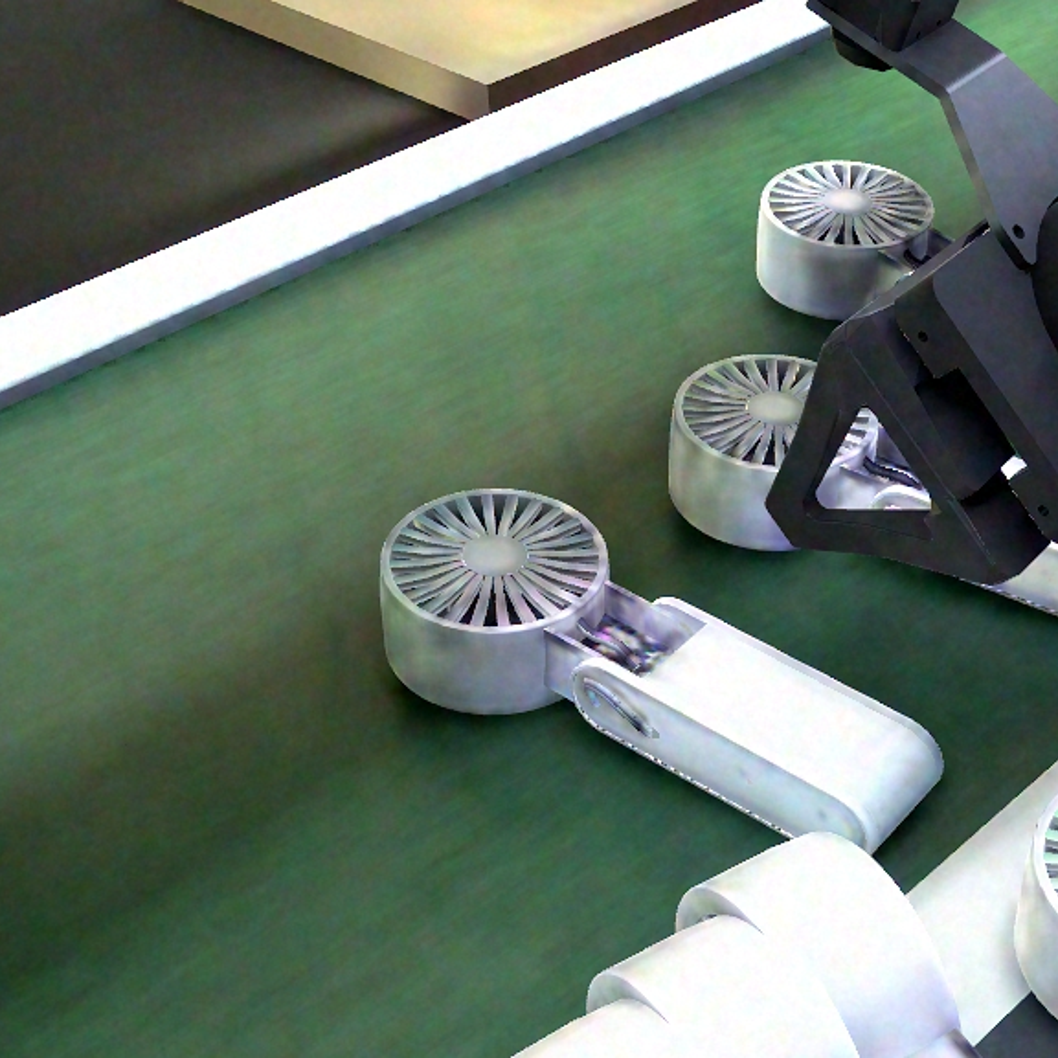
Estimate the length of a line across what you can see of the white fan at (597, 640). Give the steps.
True span ≈ 17.3 cm
Edges: (380, 558), (942, 771)
Apparent span = sqrt((942 - 380)^2 + (771 - 558)^2) = 601 px
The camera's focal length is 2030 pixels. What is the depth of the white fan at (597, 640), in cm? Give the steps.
Depth = focal length * true span / apparent span = 2030 * 17.3 / 601 = 58.4 cm
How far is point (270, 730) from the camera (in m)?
0.58
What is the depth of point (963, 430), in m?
0.44
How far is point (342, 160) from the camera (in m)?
0.94
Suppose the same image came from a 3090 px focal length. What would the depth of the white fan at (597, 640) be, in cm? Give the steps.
Depth = focal length * true span / apparent span = 3090 * 17.3 / 601 = 88.9 cm
